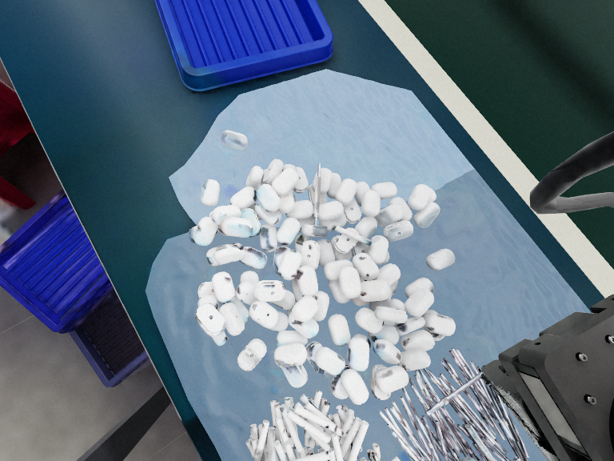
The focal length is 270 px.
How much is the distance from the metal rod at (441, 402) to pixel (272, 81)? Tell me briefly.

About 39.8 centimeters apart.

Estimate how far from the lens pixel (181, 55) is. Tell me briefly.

It's roughly 32.6 centimeters from the lens.

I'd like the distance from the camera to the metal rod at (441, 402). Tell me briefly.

I'd say 20.6 centimeters.

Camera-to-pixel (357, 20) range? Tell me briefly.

It's about 42.2 centimeters away.

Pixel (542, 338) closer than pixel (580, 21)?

Yes.

